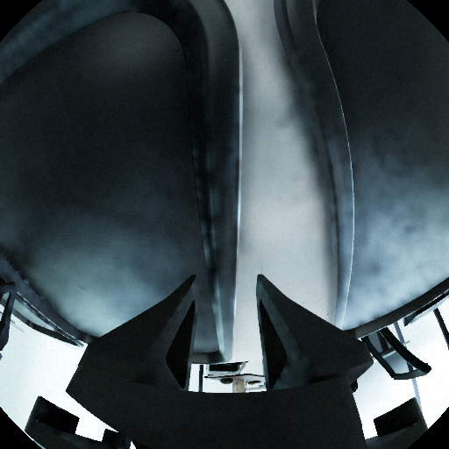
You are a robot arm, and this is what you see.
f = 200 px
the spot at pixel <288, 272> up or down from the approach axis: down
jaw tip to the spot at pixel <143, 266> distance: 6 centimeters
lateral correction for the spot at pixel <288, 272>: right
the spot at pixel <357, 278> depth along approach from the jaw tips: 2 centimeters
